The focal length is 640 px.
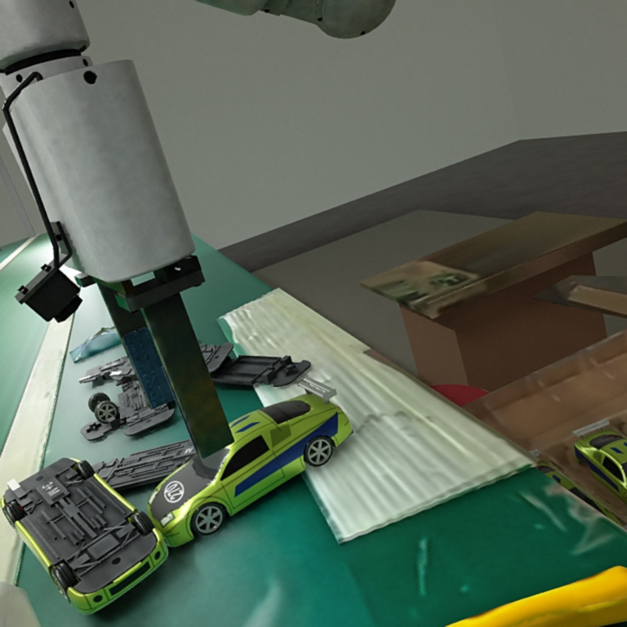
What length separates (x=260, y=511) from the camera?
39.0cm

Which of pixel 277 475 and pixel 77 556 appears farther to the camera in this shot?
pixel 277 475

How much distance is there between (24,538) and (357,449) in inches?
8.17

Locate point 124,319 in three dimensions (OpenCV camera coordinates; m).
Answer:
(-0.120, 0.004, 0.407)

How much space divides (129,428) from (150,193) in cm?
32.7

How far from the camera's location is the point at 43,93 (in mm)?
257

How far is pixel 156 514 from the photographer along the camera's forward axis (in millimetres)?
388

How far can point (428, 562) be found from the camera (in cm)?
30.7

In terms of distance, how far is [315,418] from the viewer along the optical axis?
1.342 ft

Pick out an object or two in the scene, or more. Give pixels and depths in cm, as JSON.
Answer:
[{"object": "black chassis", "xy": [243, 372], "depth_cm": 58.2}, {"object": "wheel axle", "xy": [98, 401], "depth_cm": 62.8}, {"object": "overturned green car", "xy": [69, 502], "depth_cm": 39.0}, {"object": "green toy car", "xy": [228, 484], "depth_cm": 38.2}]

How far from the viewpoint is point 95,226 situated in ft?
0.91

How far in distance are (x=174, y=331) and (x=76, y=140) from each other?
101mm

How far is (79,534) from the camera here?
36.1 centimetres

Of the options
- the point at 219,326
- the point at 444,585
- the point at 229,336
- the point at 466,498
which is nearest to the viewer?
the point at 444,585

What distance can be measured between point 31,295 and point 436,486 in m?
0.24

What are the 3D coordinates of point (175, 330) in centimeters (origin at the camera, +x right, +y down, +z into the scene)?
(-6.8, 0.8, 31.7)

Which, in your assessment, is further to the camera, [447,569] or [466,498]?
[466,498]

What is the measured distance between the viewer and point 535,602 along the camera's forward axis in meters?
0.25
